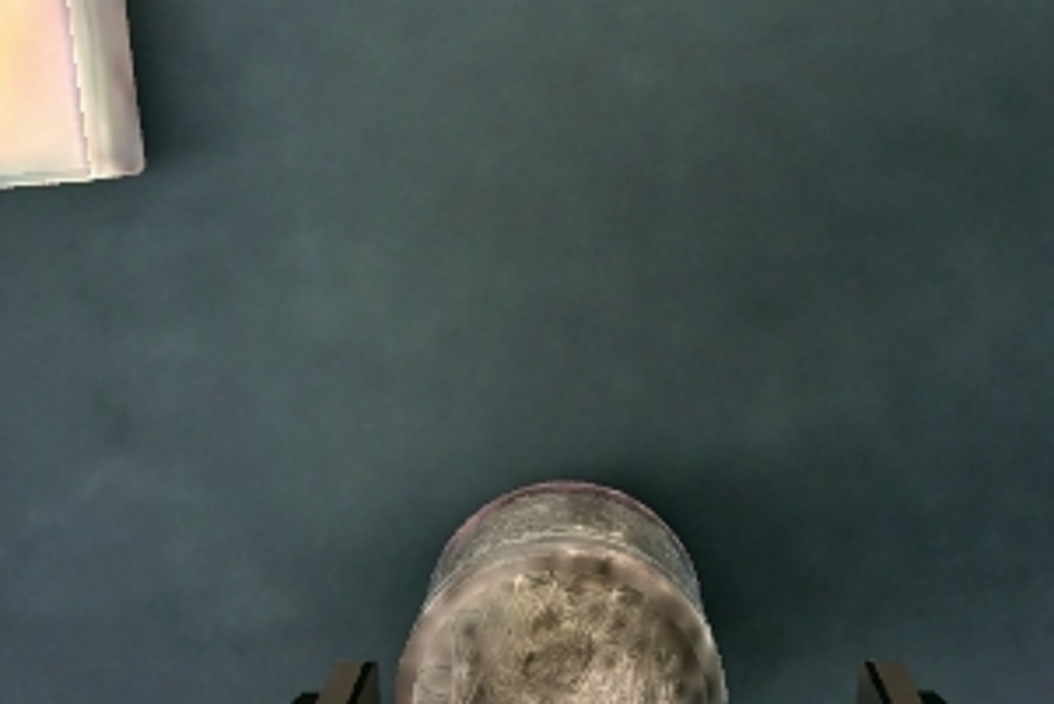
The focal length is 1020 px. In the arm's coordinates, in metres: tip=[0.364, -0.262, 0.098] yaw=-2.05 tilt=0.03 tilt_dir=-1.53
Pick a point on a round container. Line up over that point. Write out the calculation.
Round container: pixel (541, 516)
Where the gripper would land: (612, 613)
Error right in the image ≈ -0.013 m
Error up in the image ≈ 0.028 m
Image right, in the arm's axes = (cos(yaw), sin(yaw)) = (cos(-2.05), sin(-2.05)) = (-0.461, -0.887)
Image up, in the arm's axes = (-sin(yaw), cos(yaw)) = (0.887, -0.461)
Move = error right * image right + error up * image up = -0.013 * (-0.461, -0.887) + 0.028 * (0.887, -0.461) = (0.031, -0.001) m
New position = tip + move = (0.364, -0.262) + (0.031, -0.001) = (0.395, -0.263) m
Length of the move = sqrt(0.031^2 + (-0.001)^2) = 0.031 m
Already lined up (within 0.02 m)? 0.031 >= 0.02, so no
